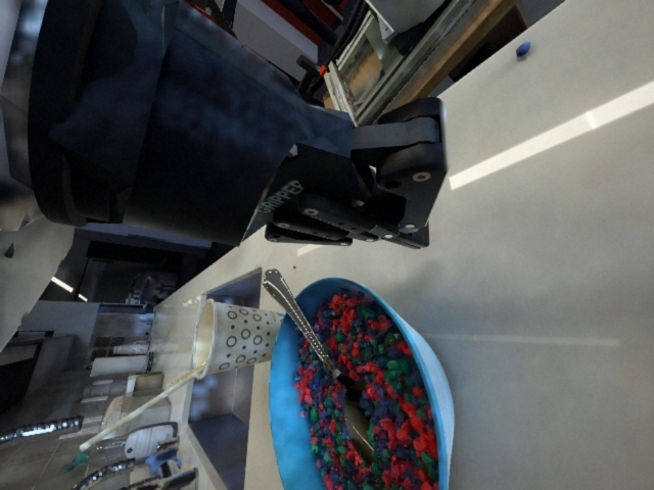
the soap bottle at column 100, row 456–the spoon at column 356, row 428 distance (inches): 35.7
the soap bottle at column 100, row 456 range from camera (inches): 26.2
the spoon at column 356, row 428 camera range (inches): 7.2
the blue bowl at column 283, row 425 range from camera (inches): 8.8
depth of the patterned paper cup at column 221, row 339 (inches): 10.4
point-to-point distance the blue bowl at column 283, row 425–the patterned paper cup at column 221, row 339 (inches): 4.1
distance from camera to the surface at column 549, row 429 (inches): 5.1
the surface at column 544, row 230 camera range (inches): 5.8
